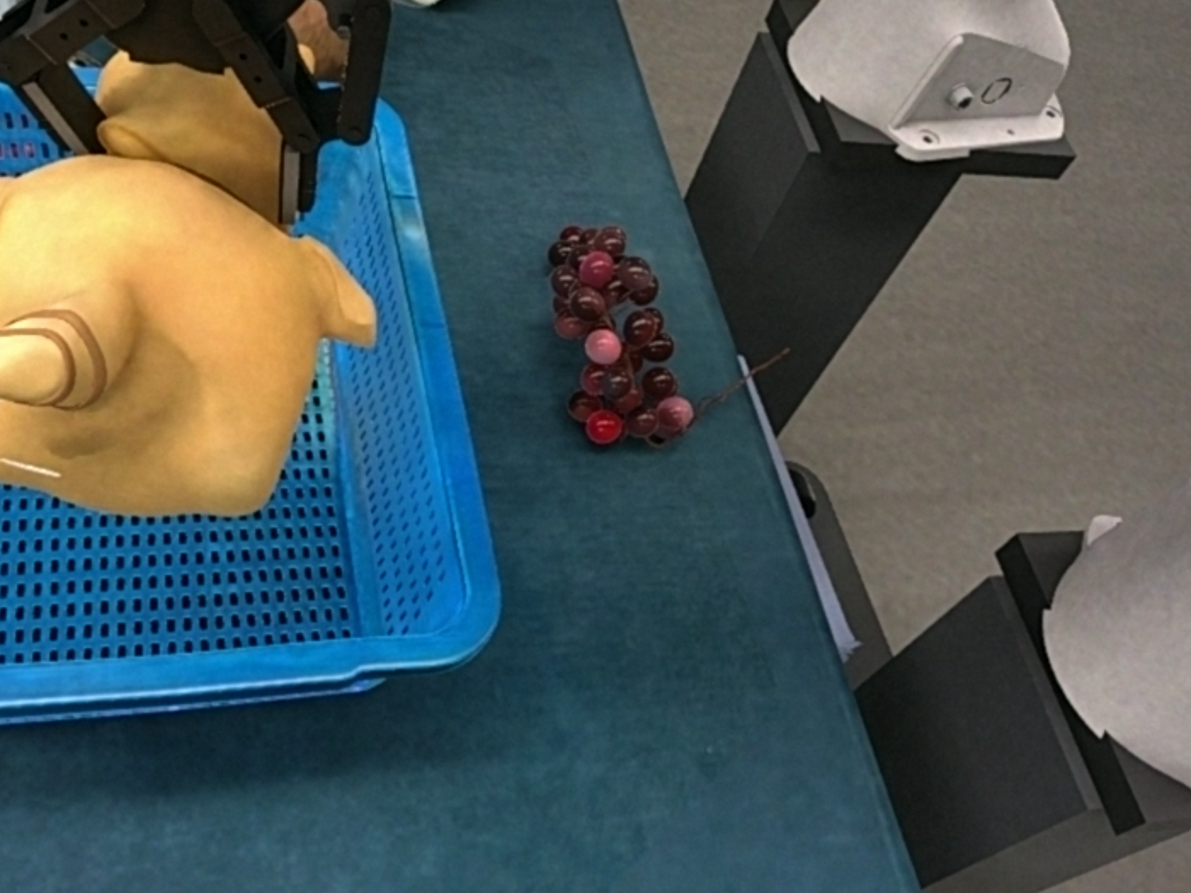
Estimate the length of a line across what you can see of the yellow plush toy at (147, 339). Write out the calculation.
Physical span ~ 13.7 cm
Opposite edges: (28, 173), (265, 503)
Span in pixels = sqrt((265 - 28)**2 + (503 - 173)**2) = 406 px
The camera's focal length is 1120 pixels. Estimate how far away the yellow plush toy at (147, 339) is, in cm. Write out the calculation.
Depth = focal length * physical span / span in pixels = 1120 * 13.7 / 406 = 37.8 cm
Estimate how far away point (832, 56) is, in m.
0.818
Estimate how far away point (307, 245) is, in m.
0.416
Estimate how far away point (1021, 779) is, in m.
0.634
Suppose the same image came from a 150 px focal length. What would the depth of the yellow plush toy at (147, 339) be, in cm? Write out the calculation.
Depth = focal length * physical span / span in pixels = 150 * 13.7 / 406 = 5.1 cm
